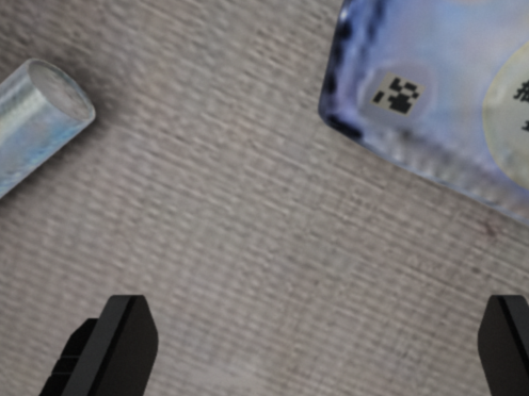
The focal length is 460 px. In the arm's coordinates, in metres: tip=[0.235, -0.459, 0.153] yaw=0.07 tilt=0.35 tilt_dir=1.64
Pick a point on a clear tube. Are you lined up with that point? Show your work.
Clear tube: at (13, 117)
Spot straight below the gripper: (321, 163)
Gap right in the image ≈ -0.159 m
Gap up in the image ≈ 0.034 m
Image right, in the arm's axes = (cos(yaw), sin(yaw)) = (cos(0.07), sin(0.07)) = (0.998, 0.070)
Image up, in the arm's axes = (-sin(yaw), cos(yaw)) = (-0.070, 0.998)
Move = gap right * image right + gap up * image up = -0.159 * (0.998, 0.070) + 0.034 * (-0.070, 0.998) = (-0.161, 0.023) m
Target = tip + move = (0.235, -0.459) + (-0.161, 0.023) = (0.074, -0.436) m
Length of the move = sqrt((-0.161)^2 + 0.023^2) = 0.163 m
Lined up (within 0.02 m)? 0.163 >= 0.02, so no
